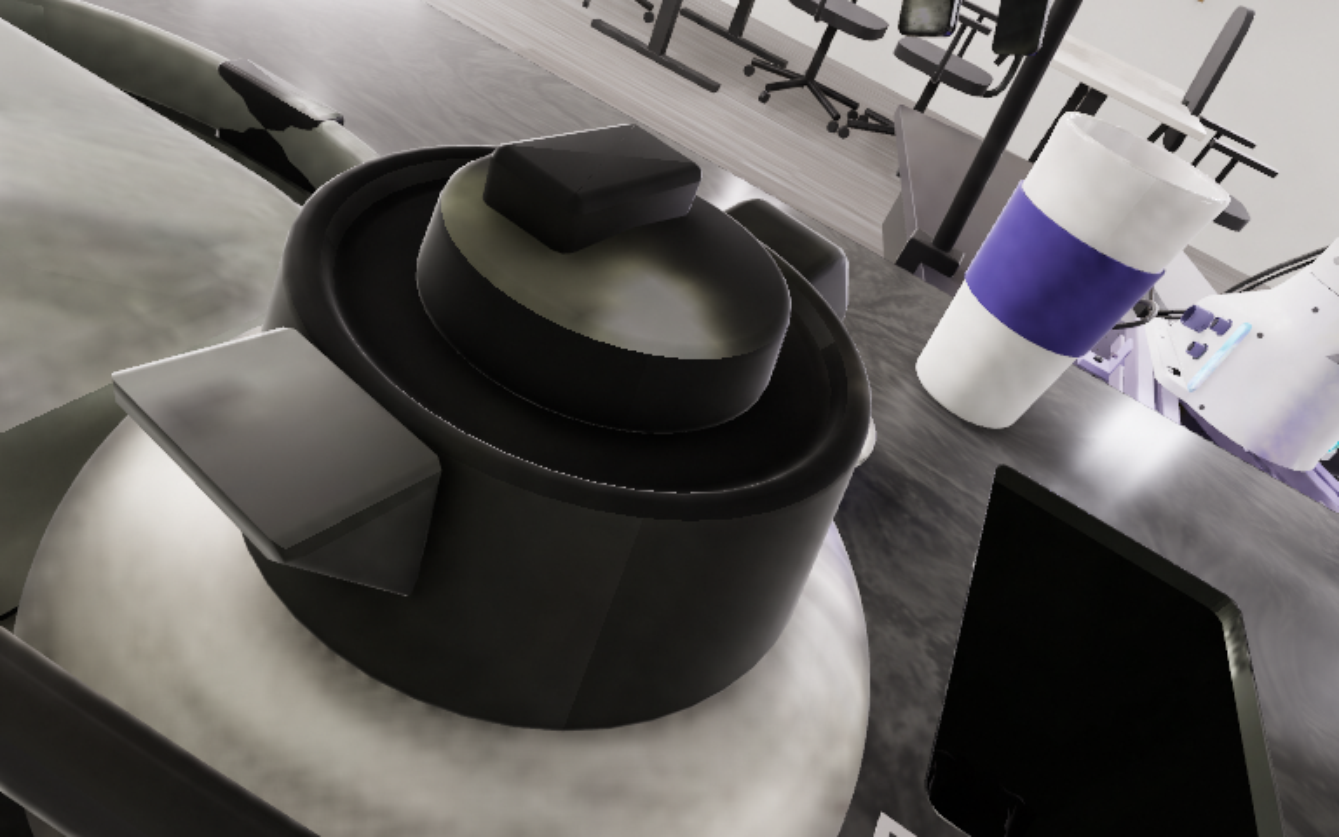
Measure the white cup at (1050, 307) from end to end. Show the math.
Actual size ≈ 17.4 cm
Edge pixels: (976, 423), (1155, 145)
Apparent size = √((1155 − 976)² + (423 − 145)²) = 331 px
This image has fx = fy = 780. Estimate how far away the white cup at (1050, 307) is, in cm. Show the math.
Distance = focal length × actual size ÷ apparent size = 780 × 17.4 ÷ 331 = 41.0 cm
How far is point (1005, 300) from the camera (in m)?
0.412
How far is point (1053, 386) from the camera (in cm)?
53.4
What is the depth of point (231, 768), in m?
0.097
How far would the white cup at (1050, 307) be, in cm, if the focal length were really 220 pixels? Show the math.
Distance = focal length × actual size ÷ apparent size = 220 × 17.4 ÷ 331 = 11.6 cm
